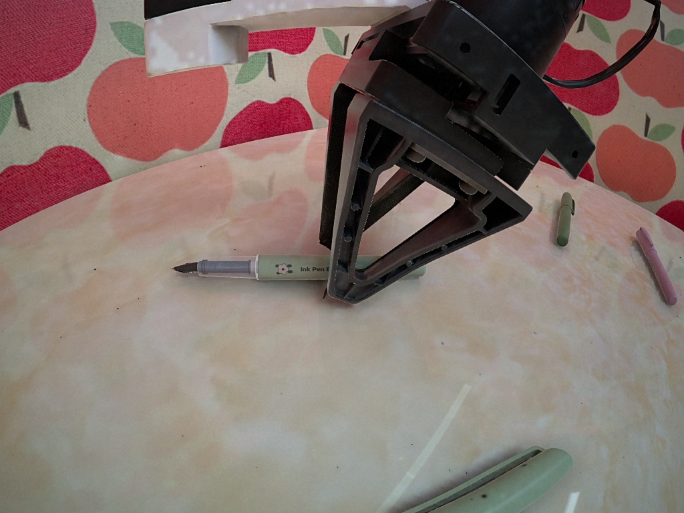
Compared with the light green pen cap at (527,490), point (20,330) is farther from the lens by 36 mm.
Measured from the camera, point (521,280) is 157 mm away.
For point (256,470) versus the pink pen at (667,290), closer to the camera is point (256,470).
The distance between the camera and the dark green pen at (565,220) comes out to 212 mm.
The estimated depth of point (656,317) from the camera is 130 mm.
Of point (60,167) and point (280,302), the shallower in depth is point (280,302).
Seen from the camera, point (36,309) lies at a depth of 104 mm.
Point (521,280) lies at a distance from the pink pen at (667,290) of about 152 mm.
